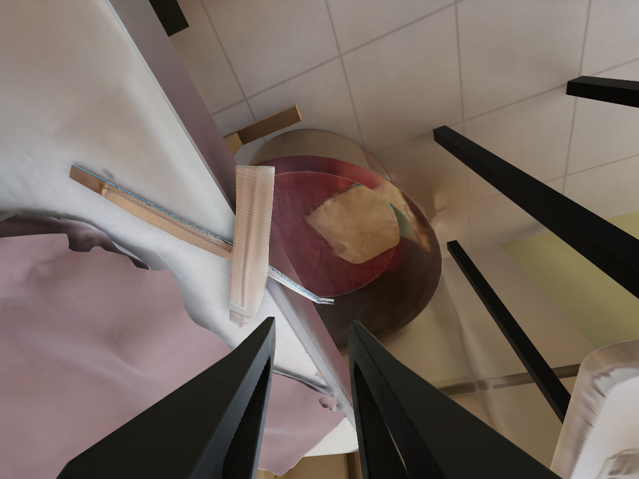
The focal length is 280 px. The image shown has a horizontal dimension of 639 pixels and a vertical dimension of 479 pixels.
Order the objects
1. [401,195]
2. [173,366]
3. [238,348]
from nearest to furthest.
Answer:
[238,348]
[173,366]
[401,195]

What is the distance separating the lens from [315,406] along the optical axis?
24.3 centimetres

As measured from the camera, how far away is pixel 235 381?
6.1 centimetres

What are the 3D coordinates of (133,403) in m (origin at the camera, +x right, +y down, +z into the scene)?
(-0.163, 0.143, 0.228)

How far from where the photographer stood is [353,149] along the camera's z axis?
0.81 m

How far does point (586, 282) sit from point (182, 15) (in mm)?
1368

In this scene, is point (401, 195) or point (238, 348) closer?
point (238, 348)

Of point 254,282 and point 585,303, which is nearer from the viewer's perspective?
point 254,282

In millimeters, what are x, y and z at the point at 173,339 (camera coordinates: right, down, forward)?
(-87, 60, 157)

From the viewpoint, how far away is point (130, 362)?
15.1 cm

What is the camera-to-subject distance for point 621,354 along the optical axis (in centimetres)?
25.7

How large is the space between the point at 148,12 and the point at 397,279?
92.4cm

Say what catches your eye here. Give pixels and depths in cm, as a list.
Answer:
- narrow tan strip (164,224): 14.7 cm

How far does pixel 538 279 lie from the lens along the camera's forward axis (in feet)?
3.24

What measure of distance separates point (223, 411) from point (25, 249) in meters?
0.16

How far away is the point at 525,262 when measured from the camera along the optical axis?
1055 mm

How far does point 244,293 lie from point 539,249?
1239mm

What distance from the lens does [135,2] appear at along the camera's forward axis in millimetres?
112
